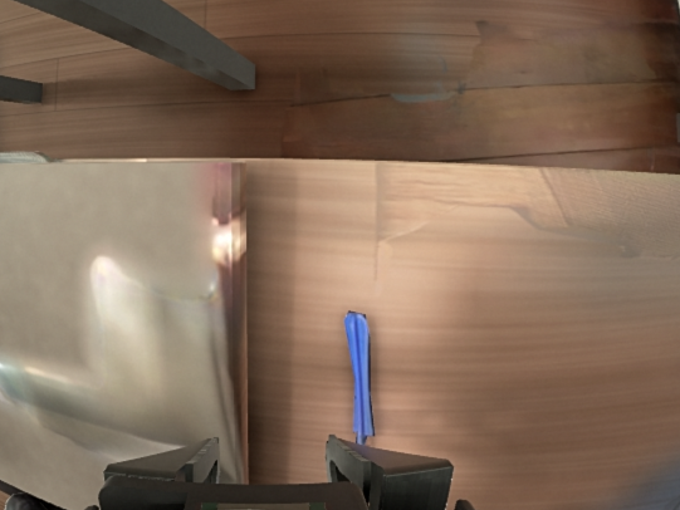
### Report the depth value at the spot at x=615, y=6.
828 mm

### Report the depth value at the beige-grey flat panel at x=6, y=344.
231 mm

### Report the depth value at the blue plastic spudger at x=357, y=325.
227 mm

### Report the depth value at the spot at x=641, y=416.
228 mm

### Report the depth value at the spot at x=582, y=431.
233 mm

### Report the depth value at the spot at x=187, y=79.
951 mm

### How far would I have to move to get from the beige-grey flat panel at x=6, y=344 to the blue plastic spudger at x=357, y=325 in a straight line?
218 mm

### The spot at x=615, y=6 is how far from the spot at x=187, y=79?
1037 mm

